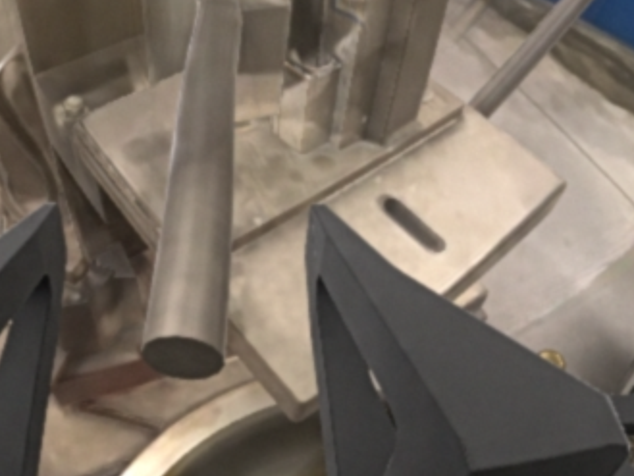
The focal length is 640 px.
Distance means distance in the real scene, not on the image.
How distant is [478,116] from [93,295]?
12.01 inches

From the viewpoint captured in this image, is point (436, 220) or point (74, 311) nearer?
point (436, 220)

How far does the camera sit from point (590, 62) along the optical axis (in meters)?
1.09

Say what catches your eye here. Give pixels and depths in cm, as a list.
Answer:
- metal plate [307, 130]: 25.2 cm

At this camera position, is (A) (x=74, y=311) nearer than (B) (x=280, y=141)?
No

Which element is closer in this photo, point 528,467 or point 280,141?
point 528,467

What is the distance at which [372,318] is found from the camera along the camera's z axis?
0.09m

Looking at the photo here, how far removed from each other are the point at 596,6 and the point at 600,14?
0.054 ft

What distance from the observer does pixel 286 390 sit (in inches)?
8.29

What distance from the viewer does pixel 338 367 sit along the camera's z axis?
11.4 cm

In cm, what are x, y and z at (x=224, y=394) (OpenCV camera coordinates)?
(-7.8, 14.0, 55.8)

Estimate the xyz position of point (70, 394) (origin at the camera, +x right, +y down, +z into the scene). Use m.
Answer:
(-0.206, 0.141, 0.516)

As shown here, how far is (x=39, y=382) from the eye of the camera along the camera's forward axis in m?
0.11

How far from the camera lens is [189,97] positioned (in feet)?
0.47

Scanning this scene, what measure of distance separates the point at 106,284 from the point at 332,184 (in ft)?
0.91

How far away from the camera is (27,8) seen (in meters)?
0.33

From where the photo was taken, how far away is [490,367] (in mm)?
70

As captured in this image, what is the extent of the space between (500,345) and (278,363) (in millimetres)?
148
